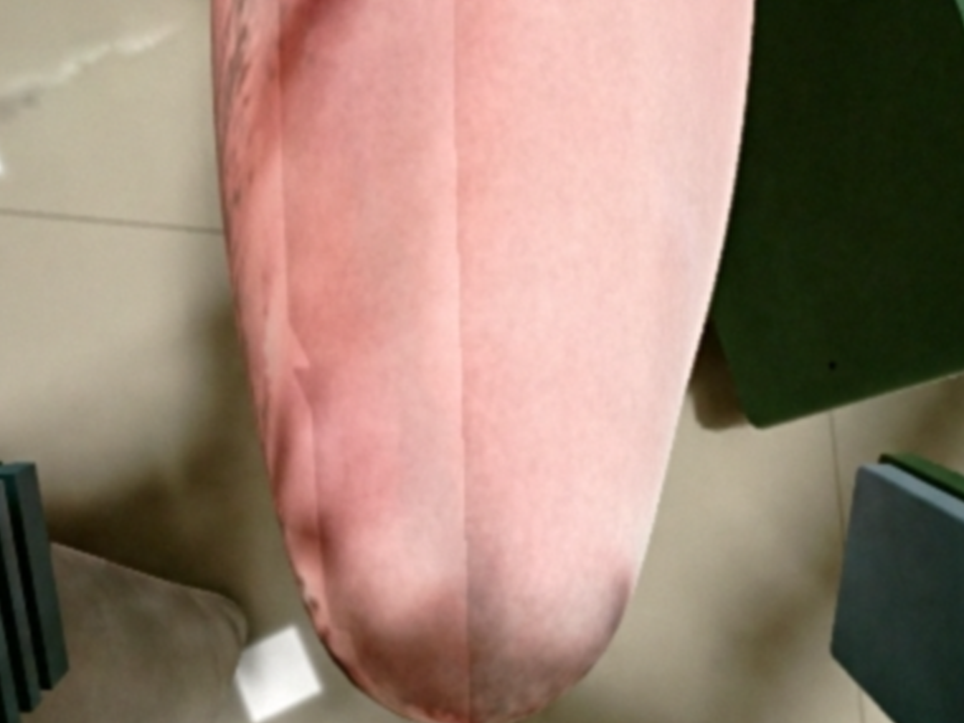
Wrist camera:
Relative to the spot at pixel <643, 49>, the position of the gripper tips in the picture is lower.
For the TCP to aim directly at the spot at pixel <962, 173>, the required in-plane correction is 20.7 centimetres right and 5.9 centimetres up.
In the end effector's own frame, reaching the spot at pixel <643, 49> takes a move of 2.5 centimetres right, 5.6 centimetres up and 2.8 centimetres forward.
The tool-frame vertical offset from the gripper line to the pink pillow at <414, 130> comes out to 4.5 centimetres up.
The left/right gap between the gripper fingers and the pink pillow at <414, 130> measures 0.3 centimetres left.
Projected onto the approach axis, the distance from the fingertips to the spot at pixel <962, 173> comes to 24.4 centimetres.
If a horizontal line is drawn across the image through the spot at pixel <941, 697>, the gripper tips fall above it.
